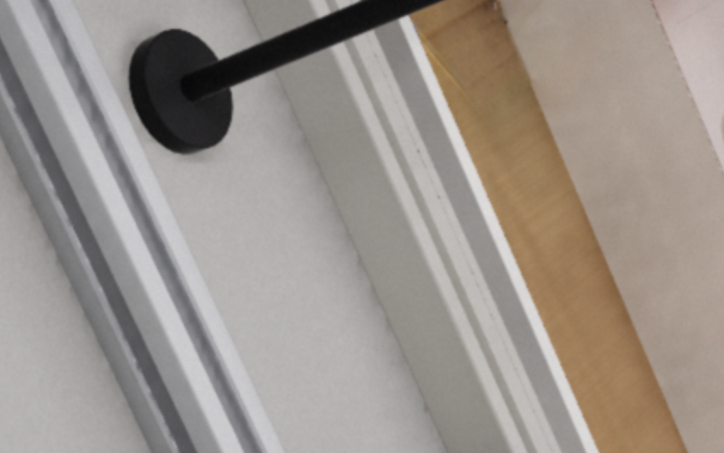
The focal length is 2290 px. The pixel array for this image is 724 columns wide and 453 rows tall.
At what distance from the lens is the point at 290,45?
3.422 feet

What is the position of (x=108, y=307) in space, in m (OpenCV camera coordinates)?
(-0.112, 0.036, 1.004)

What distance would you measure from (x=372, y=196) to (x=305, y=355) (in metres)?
0.09

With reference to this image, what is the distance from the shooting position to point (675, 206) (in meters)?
1.40

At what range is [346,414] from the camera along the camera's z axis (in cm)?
113.6

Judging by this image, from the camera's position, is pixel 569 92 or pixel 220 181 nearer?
pixel 220 181

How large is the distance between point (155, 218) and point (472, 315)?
0.753ft

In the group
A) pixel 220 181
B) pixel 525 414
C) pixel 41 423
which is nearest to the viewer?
pixel 41 423

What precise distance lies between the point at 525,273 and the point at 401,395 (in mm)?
217

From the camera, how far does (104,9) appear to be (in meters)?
1.08

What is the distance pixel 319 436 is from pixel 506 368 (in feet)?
0.39

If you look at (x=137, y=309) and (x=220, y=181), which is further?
(x=220, y=181)

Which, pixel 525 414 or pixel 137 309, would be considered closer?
pixel 137 309

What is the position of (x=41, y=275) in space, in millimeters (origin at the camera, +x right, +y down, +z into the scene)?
(-140, 21, 999)

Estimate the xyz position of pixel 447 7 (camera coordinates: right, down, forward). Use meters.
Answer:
(0.051, -0.132, 1.378)

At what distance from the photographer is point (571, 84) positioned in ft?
4.63

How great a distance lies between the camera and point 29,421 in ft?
3.19

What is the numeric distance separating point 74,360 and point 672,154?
51.3 cm

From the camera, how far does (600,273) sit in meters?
1.43

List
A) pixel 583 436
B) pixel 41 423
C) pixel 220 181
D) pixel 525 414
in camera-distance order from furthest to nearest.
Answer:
1. pixel 583 436
2. pixel 525 414
3. pixel 220 181
4. pixel 41 423

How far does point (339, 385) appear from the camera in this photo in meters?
1.14

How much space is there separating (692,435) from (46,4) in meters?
0.61

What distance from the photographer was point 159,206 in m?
1.01
